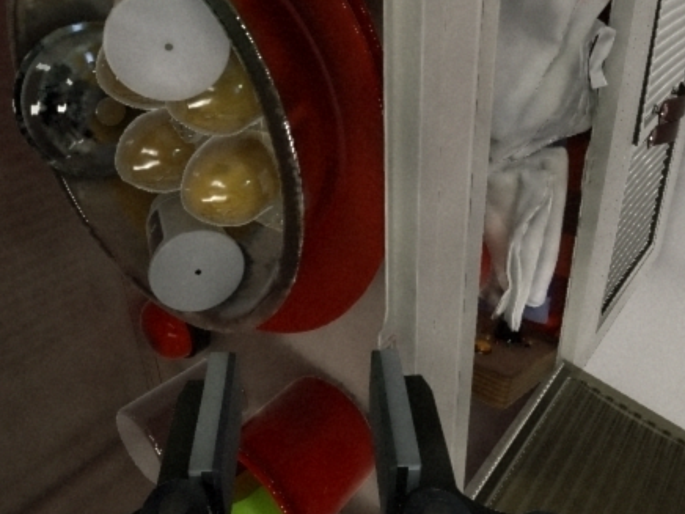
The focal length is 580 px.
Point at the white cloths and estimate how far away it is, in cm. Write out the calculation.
Pixel: (523, 257)
Endpoints: (514, 329), (530, 154)
Span in pixels = sqrt((530 - 514)^2 + (329 - 154)^2) = 176 px
Actual span ≈ 15.2 cm
Depth = focal length * actual span / span in pixels = 580 * 15.2 / 176 = 50.1 cm
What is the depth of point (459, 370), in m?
0.307
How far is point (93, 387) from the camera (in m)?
0.487
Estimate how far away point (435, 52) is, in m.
0.208
